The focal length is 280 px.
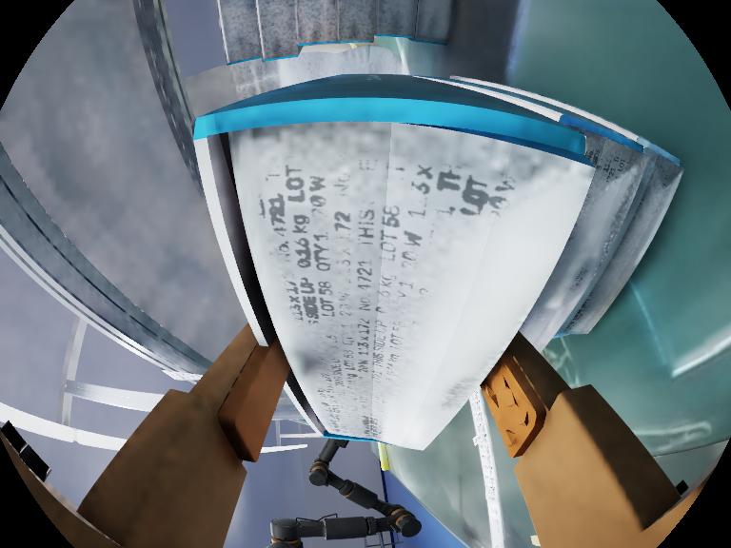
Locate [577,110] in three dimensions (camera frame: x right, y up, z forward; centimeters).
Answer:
(8.4, 6.5, 7.3)

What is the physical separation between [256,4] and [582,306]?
37.9 cm

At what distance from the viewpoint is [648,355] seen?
0.08 metres

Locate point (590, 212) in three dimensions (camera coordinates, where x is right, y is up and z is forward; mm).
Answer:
(71, 19, 65)

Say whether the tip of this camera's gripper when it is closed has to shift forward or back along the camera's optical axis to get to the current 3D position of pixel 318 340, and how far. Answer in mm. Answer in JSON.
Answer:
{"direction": "back", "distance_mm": 18}

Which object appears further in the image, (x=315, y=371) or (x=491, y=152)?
(x=315, y=371)

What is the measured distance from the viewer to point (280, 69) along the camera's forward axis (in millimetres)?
393

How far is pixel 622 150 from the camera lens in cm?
4.9

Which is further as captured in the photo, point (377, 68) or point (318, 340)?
point (377, 68)

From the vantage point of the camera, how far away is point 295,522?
532 millimetres

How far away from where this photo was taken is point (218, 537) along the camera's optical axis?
0.90 inches

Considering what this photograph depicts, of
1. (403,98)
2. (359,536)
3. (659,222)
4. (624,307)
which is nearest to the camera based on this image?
(403,98)

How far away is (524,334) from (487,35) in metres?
0.24

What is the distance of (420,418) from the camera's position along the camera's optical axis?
6.4cm

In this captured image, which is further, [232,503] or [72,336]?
[72,336]

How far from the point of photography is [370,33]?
221 mm

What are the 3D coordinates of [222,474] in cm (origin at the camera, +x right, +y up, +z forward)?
(-2.1, -3.0, 3.0)

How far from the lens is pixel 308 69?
1.347ft

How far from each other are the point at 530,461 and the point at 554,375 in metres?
0.01

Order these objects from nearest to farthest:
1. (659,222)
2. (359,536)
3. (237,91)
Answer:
(659,222), (237,91), (359,536)

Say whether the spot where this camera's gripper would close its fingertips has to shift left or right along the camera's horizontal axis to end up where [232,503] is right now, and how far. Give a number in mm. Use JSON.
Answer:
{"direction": "left", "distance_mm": 25}

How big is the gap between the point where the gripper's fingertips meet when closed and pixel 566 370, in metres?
0.16

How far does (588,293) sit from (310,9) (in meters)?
0.34

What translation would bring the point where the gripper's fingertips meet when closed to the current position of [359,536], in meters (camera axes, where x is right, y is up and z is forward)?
(-0.021, -0.728, 0.464)

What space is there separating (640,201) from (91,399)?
40.82 inches

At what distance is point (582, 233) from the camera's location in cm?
7.0
